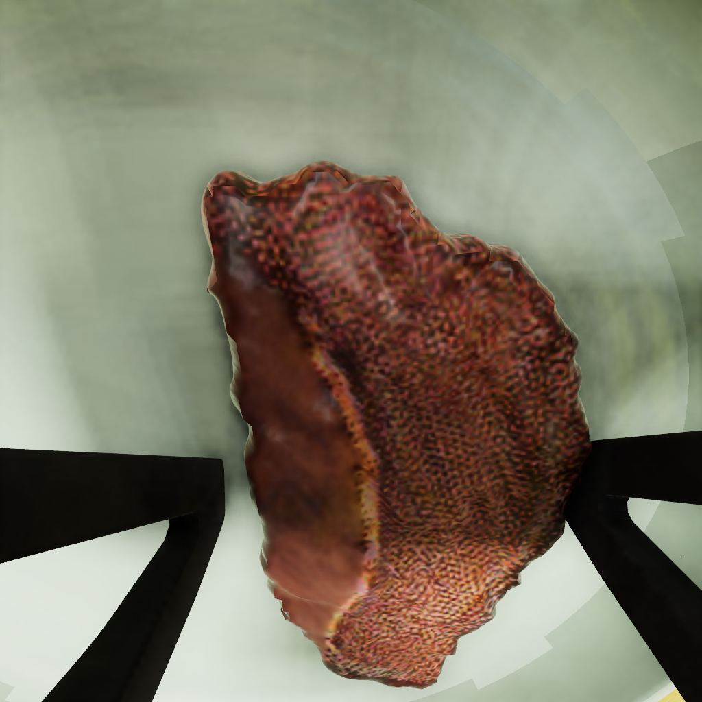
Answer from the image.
Q: If you stretched a string from the brown meat slice seen at (381, 452) straight to point (530, 477), how long would it be?
A: Approximately 1.2 in.
Q: the brown meat slice seen at (381, 452) further than 1.2 in from cam
Yes or no?
A: Yes.
Q: Point (419, 432) is how far from point (249, 578)?
A: Approximately 2.8 in.
Q: i need the depth for point (249, 578)
A: Approximately 4.0 in.
